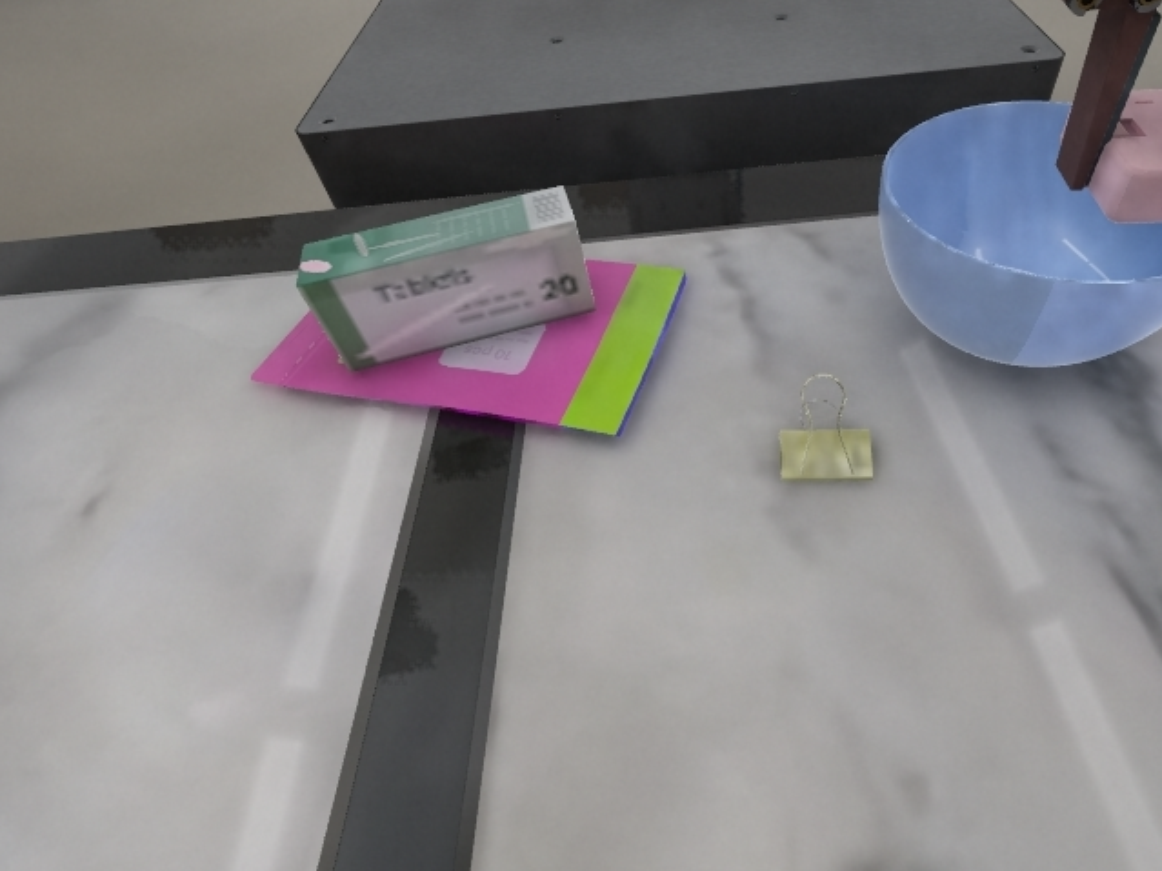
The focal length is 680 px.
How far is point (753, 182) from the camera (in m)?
0.46
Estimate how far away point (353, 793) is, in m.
0.23
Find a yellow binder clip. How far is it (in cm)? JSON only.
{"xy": [826, 460], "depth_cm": 29.7}
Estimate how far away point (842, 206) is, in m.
0.43
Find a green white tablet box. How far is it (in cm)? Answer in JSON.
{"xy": [382, 304], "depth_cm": 33.0}
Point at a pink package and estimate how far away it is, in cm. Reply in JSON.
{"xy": [610, 350], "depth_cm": 34.8}
